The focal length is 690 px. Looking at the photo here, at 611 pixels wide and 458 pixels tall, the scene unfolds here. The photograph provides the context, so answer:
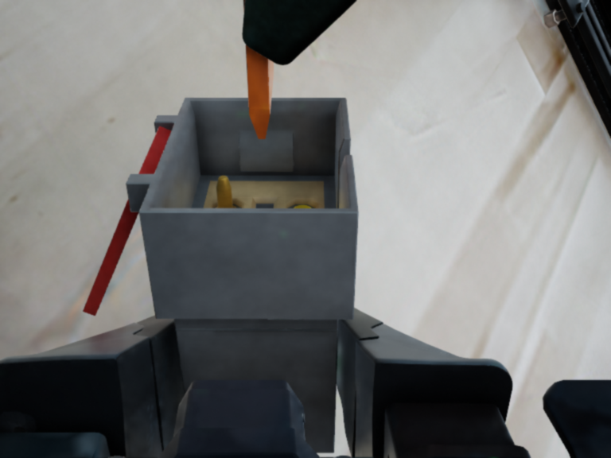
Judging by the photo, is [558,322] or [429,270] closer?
[429,270]

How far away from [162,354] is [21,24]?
0.132m

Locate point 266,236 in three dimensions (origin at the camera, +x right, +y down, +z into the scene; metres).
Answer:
(-0.008, 0.002, 0.150)

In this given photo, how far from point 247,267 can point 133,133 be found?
0.398 feet

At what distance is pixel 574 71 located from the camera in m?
0.511

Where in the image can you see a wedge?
[262, 86]

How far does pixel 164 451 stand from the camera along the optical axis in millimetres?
114

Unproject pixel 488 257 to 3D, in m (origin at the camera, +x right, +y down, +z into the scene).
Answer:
(0.107, 0.017, 0.404)

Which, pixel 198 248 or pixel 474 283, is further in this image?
pixel 474 283

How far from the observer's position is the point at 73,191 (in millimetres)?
237

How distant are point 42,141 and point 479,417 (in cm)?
16.8

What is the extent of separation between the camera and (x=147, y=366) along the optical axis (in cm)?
16.1

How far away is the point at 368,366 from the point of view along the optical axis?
149 mm

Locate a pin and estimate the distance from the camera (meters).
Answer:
(227, 203), 0.191 meters

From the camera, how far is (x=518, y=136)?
44.4 centimetres

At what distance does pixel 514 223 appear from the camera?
0.428 m

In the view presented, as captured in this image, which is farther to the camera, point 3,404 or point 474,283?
point 474,283

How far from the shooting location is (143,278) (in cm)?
25.1

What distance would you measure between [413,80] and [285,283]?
0.246 metres
